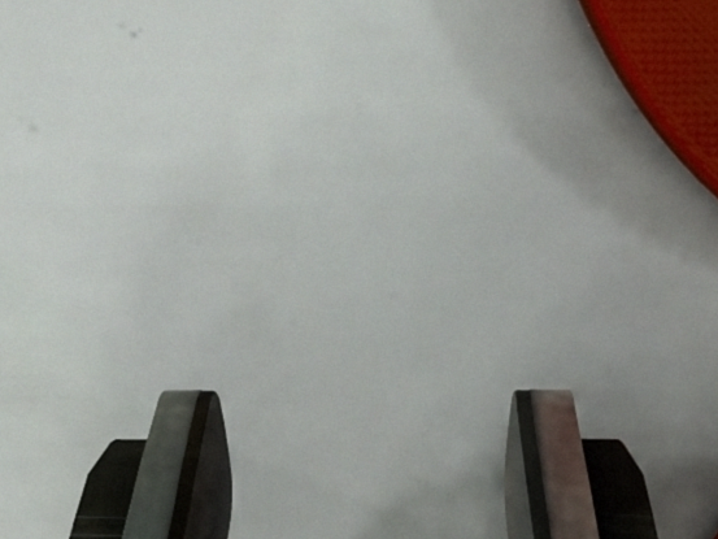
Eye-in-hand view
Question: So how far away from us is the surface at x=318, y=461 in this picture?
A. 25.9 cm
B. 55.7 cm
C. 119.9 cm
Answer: A. 25.9 cm

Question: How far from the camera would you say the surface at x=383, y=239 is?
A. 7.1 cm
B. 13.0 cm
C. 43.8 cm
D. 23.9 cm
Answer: D. 23.9 cm

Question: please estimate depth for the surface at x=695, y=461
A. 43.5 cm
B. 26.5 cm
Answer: B. 26.5 cm

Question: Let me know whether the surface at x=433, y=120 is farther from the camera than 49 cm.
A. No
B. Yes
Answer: A. No

